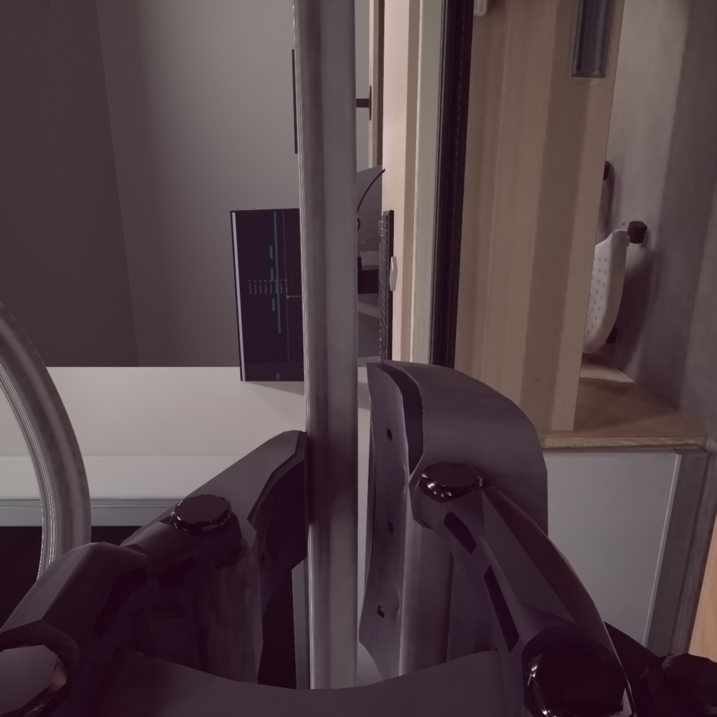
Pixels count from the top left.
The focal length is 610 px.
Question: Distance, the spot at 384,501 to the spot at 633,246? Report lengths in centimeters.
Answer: Roughly 194.5 centimeters in a straight line.

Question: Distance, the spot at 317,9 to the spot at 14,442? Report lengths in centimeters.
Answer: Roughly 164.0 centimeters in a straight line.

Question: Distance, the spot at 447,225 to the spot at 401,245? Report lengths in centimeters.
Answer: Roughly 35.8 centimeters in a straight line.

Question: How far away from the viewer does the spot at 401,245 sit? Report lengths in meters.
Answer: Its depth is about 1.343 meters.

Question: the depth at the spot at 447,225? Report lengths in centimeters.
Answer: I'd estimate 99.0 centimeters.

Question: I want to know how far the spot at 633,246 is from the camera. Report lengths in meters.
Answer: Looks like 1.836 meters.

